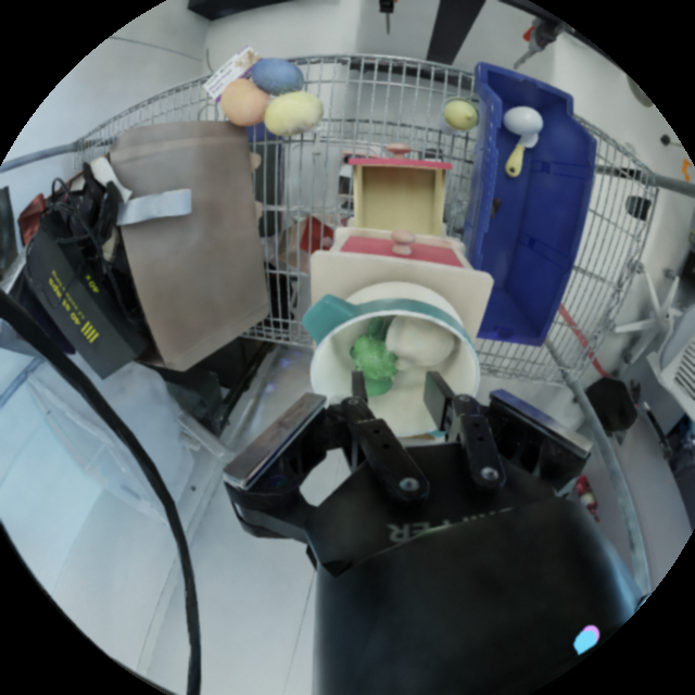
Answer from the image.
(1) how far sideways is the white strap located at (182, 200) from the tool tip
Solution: left by 22.4 cm
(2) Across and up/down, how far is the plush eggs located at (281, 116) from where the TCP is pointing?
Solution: left by 11.4 cm, up by 28.4 cm
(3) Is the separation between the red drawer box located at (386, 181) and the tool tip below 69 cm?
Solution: yep
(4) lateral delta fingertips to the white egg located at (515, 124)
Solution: right by 19.2 cm
